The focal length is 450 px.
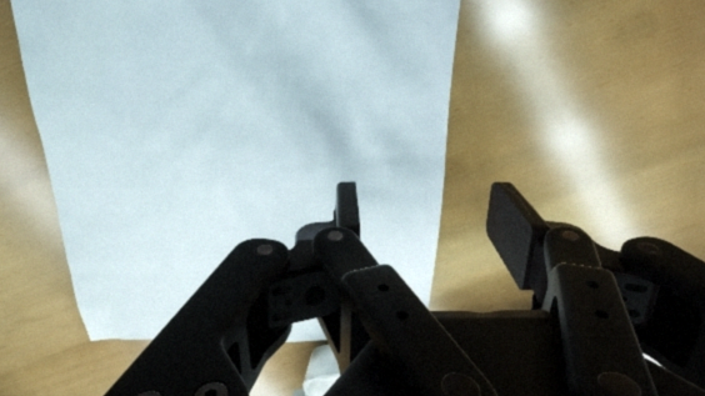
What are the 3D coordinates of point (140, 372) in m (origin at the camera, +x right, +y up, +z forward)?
(-0.036, -0.029, 0.078)

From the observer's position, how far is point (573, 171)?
19.3cm

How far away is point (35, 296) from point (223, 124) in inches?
4.97

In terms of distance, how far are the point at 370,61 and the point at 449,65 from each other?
0.100ft

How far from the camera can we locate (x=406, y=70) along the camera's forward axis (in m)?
0.17

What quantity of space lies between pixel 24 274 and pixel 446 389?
21.1cm

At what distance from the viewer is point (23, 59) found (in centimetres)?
16.3

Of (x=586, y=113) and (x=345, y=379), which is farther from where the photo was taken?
(x=586, y=113)

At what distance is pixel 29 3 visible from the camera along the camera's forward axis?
6.10 inches

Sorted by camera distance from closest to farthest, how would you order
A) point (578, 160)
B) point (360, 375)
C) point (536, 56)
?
point (360, 375) → point (536, 56) → point (578, 160)

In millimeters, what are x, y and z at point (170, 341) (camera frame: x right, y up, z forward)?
(-33, -26, 84)

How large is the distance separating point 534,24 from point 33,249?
0.23m

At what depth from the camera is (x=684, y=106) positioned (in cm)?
18.2

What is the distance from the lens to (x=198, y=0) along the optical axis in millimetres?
156

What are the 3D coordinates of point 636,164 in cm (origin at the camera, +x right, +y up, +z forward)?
(12.3, 1.5, 19.2)

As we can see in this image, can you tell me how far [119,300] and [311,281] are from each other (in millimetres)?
140

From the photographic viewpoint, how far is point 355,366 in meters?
0.08

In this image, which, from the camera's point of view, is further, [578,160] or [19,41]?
[578,160]

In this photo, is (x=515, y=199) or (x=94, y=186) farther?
(x=94, y=186)

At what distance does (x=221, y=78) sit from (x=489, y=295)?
0.517ft

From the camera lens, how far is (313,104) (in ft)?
0.57

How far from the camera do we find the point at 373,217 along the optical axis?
19.7cm

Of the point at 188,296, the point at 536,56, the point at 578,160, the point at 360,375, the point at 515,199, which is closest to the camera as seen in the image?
the point at 360,375
